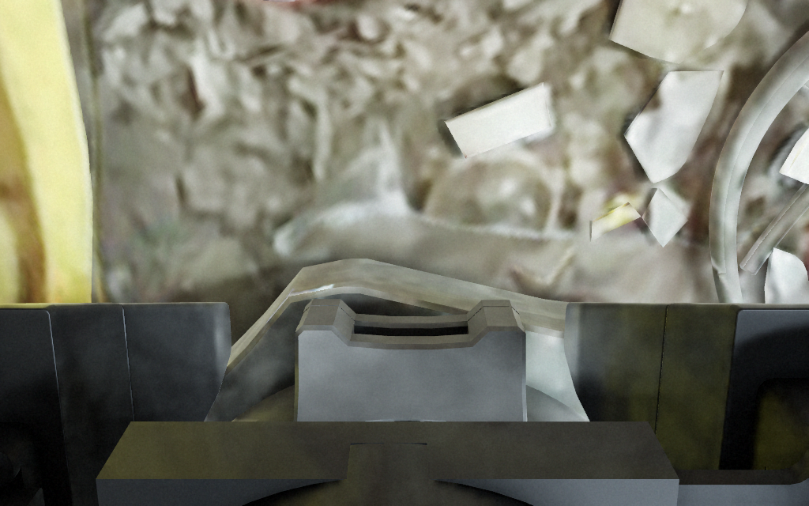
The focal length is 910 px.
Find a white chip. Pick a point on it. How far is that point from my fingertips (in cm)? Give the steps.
Where the fingertips would meet: at (397, 321), depth ≈ 18.3 cm
White chip: at (505, 116), depth ≈ 22.3 cm
Forward = object depth - fingertip depth = 22.3 - 18.3 = 4.0 cm
Right of the fingertips ≈ 2.6 cm
Down from the fingertips ≈ -4.7 cm
Distance = √(forward² + right² + down²) = √(4.0² + 2.6² + (-4.7)²) = 6.7 cm
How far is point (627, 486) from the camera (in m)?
0.07
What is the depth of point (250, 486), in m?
0.07
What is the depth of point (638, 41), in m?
0.22
